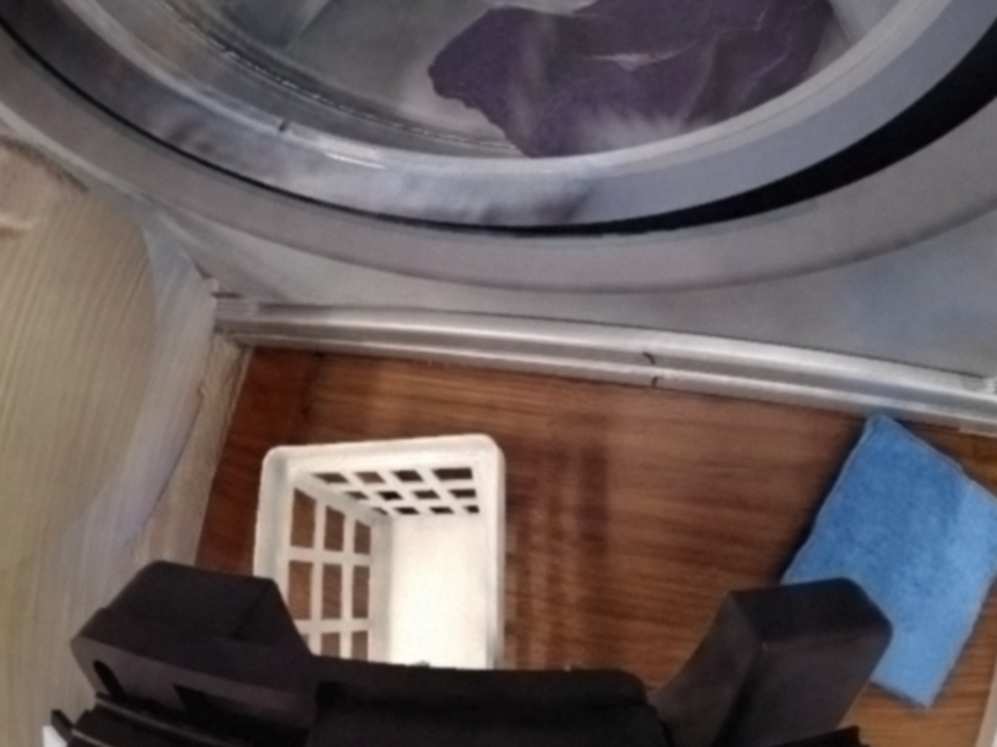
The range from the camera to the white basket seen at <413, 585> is 22 cm.
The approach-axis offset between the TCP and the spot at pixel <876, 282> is 2 cm.
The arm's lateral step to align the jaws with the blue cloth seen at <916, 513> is 18 cm right.
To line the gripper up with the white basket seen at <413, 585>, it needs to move 4 cm left.
